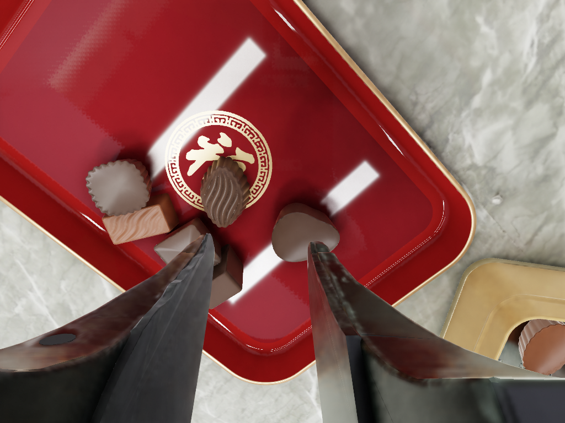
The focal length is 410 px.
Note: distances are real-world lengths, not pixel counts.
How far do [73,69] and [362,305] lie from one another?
18.2cm

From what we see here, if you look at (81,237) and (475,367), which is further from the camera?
(81,237)

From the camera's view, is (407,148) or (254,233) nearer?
(407,148)

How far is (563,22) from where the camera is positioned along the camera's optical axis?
186mm

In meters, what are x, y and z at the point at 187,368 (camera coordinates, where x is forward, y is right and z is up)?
(0.111, -0.026, -0.043)

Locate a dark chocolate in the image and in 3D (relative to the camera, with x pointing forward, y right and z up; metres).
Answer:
(223,206), at (0.207, -0.030, 0.003)

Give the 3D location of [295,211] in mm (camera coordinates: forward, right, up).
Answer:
(202, 6, 0)

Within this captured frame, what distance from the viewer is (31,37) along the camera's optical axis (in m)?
0.191

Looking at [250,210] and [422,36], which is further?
[250,210]

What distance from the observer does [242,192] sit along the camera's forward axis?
208mm

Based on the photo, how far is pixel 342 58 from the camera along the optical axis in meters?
0.174

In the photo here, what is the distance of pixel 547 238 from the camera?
230mm

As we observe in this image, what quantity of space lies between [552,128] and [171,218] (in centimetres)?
20.0

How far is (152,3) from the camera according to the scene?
18.4 cm

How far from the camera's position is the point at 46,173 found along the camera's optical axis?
0.217m

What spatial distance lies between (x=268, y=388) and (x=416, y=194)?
0.542 ft

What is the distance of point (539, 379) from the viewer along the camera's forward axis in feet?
0.100

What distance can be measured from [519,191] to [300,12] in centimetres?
14.8
